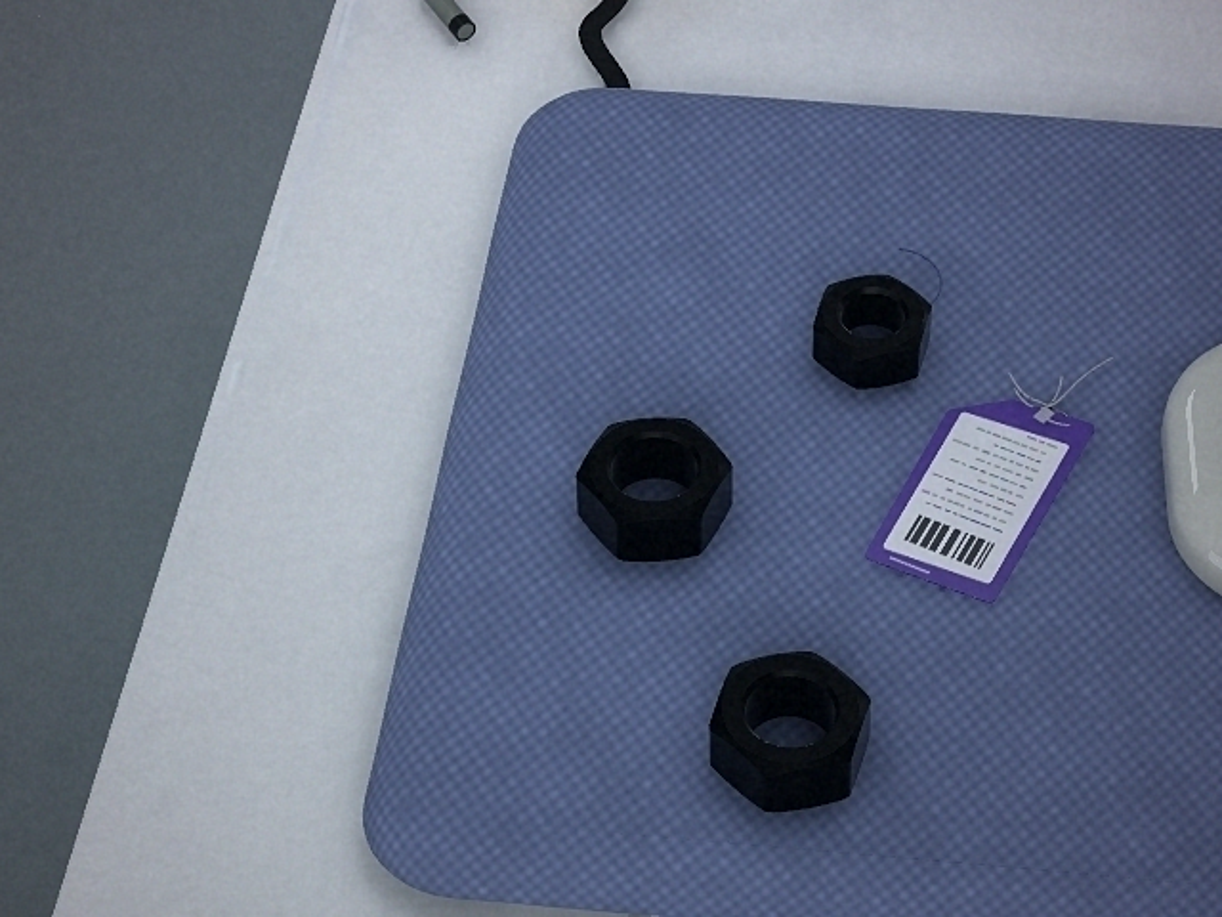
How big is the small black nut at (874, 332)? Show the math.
True span ≈ 4.8 cm
Opposite edges: (813, 332), (929, 332)
Apparent span = 929 - 813 = 116 px
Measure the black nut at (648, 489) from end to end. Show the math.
True span ≈ 6.2 cm
Opposite edges: (576, 489), (732, 489)
Apparent span = 732 - 576 = 156 px
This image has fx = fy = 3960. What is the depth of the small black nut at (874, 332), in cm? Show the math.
Depth = focal length × true span / apparent span = 3960 × 4.8 / 116 = 163.9 cm
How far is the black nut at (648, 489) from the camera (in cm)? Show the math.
Depth = focal length × true span / apparent span = 3960 × 6.2 / 156 = 157.4 cm
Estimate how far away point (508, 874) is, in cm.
147.3
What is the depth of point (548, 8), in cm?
182.4
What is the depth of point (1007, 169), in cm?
170.8
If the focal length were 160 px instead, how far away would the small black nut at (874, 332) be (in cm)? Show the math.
Depth = focal length × true span / apparent span = 160 × 4.8 / 116 = 6.6 cm
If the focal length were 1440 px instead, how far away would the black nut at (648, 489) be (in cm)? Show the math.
Depth = focal length × true span / apparent span = 1440 × 6.2 / 156 = 57.2 cm
